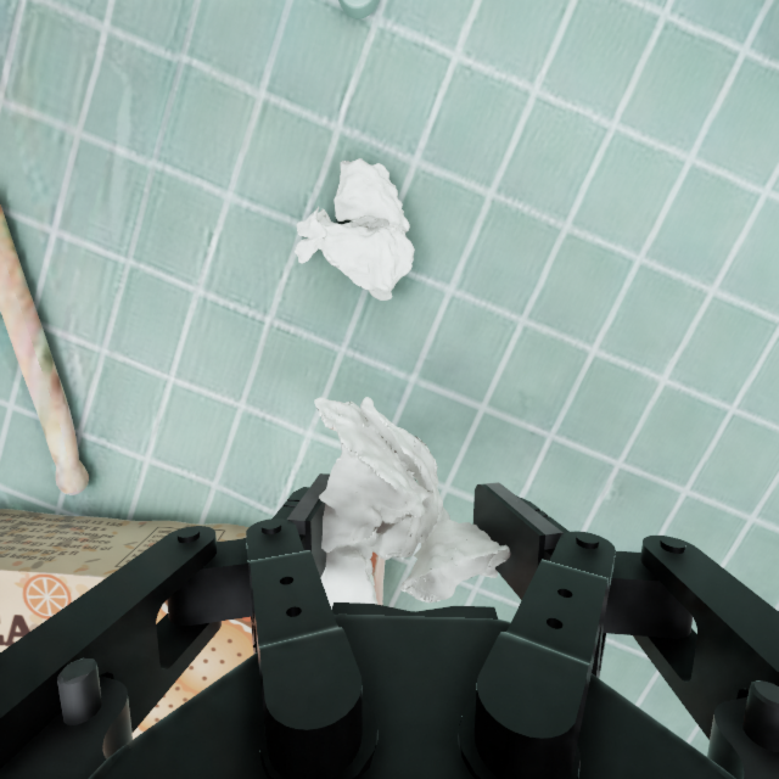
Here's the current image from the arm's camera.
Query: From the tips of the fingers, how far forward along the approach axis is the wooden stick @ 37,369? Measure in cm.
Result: 7
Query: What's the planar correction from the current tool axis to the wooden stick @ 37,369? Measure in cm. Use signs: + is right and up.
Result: [-18, 4]
